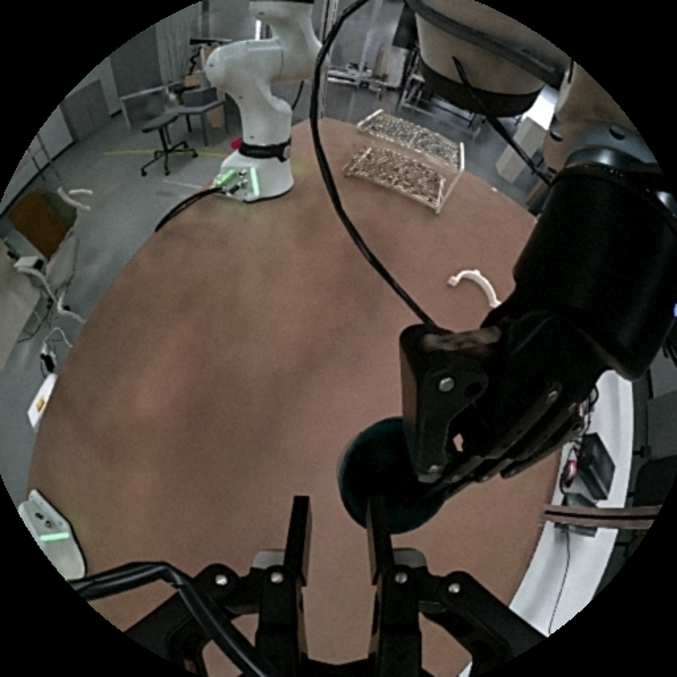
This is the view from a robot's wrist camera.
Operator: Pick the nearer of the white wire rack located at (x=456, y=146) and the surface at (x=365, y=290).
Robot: The surface at (x=365, y=290), by the look of it.
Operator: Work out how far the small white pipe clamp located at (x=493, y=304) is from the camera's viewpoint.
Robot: It's about 528 mm away.
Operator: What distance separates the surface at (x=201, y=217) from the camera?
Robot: Its depth is about 501 mm.
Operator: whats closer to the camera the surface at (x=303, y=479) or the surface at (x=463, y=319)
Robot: The surface at (x=303, y=479) is in front.
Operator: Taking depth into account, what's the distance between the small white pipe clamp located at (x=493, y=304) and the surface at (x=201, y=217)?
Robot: I'd say 744 mm.
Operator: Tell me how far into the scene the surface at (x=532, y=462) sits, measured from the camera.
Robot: About 97 mm from the camera.
